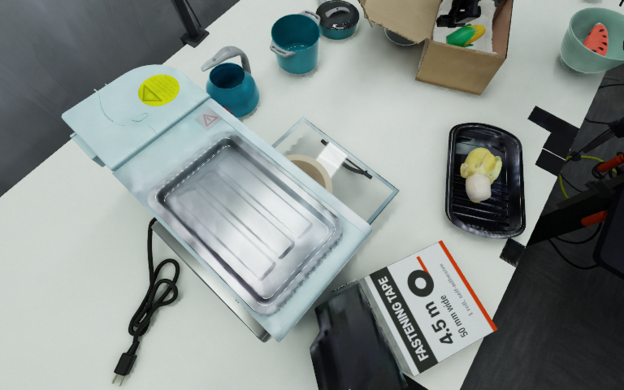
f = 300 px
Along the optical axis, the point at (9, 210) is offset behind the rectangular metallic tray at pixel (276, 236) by 22 cm.
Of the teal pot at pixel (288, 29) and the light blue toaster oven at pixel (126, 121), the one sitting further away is the teal pot.
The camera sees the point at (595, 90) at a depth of 74 cm.
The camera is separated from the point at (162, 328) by 53 cm.
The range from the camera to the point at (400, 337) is 47 cm.
